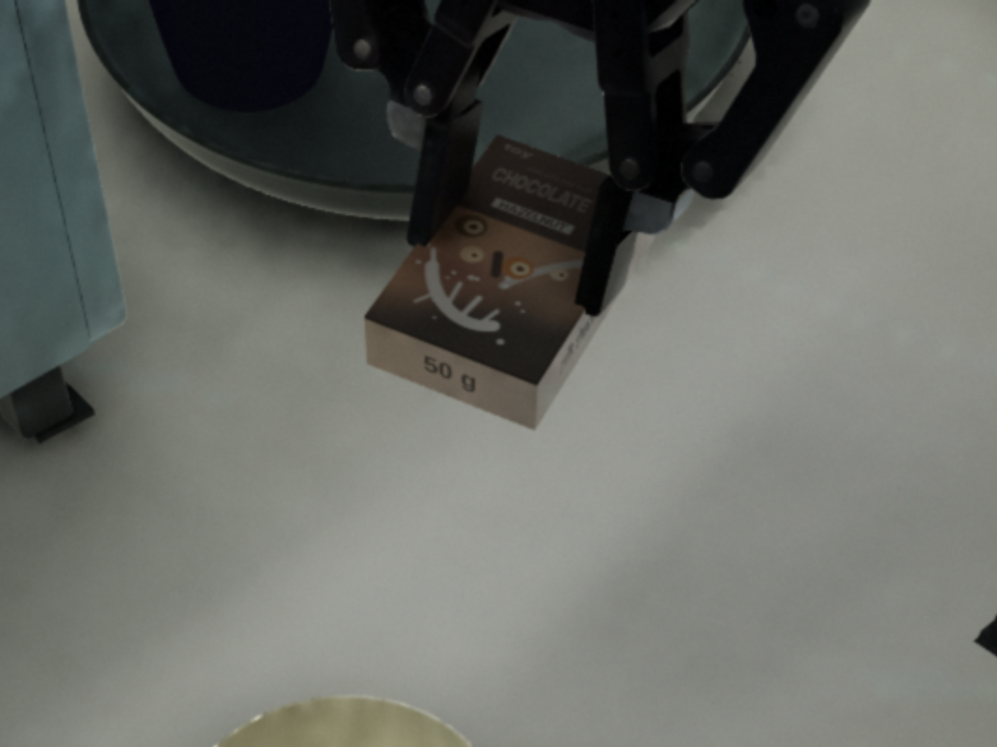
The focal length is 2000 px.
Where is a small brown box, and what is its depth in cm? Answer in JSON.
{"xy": [453, 298], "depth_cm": 50.9}
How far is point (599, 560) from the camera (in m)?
0.603
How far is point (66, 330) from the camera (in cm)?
59.8
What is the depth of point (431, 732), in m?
0.507
